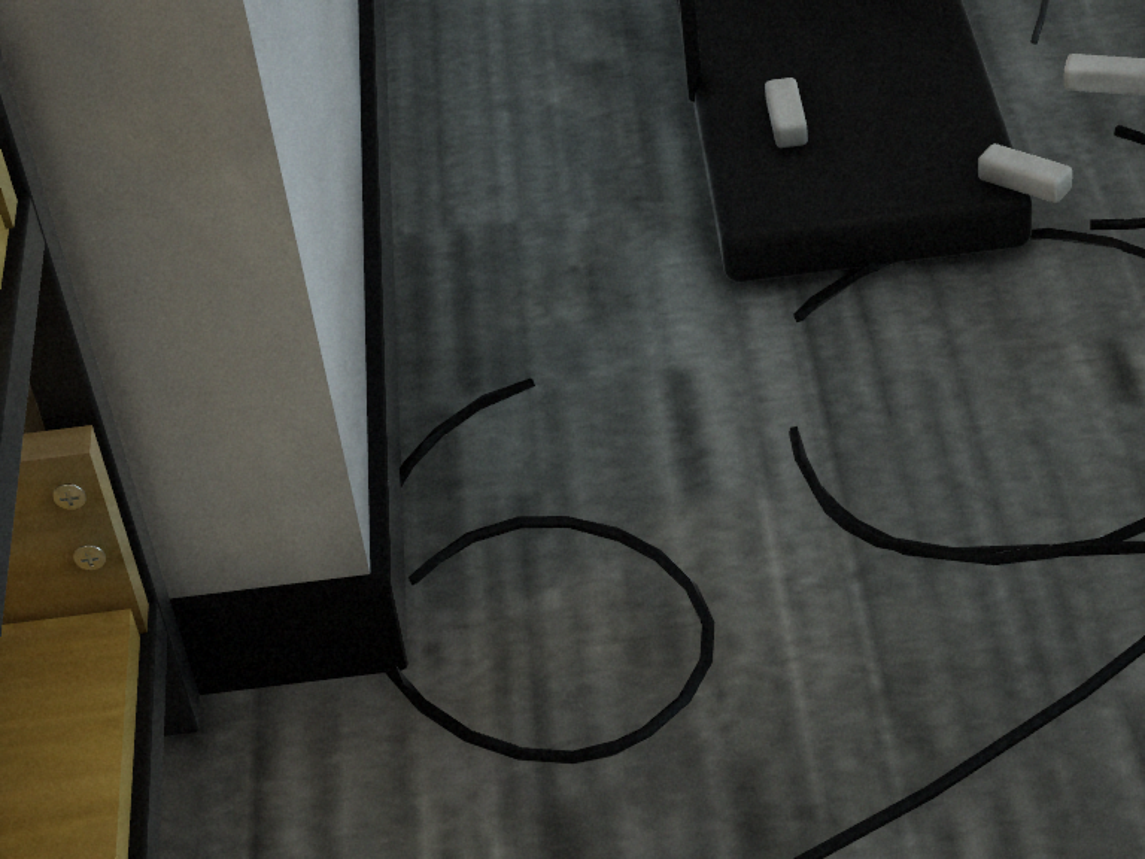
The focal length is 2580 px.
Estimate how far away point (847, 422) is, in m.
1.17
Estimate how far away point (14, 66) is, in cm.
88.8
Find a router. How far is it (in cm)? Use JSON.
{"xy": [814, 100], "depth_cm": 130.8}
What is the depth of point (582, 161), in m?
1.35
